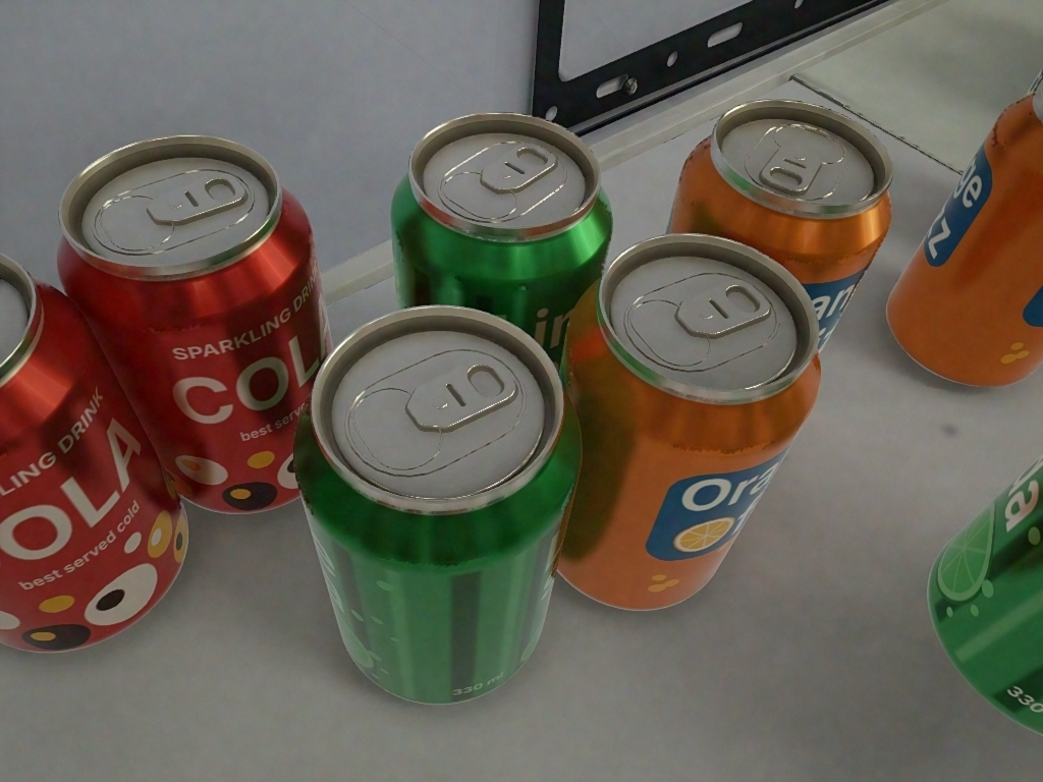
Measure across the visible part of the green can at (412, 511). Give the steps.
True size ~ 6.1 cm
Endpoints: (313, 540), (581, 462)
Size in the image = sqrt((581 - 313)**2 + (540 - 462)**2) = 279 px
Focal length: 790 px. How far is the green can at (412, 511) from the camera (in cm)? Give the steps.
Depth = focal length * true size / size in the image = 790 * 6.1 / 279 = 17.3 cm
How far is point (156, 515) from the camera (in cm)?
22.9
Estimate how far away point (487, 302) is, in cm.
21.6
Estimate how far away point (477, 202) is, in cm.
21.6
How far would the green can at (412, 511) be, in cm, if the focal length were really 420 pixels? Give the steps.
Depth = focal length * true size / size in the image = 420 * 6.1 / 279 = 9.2 cm
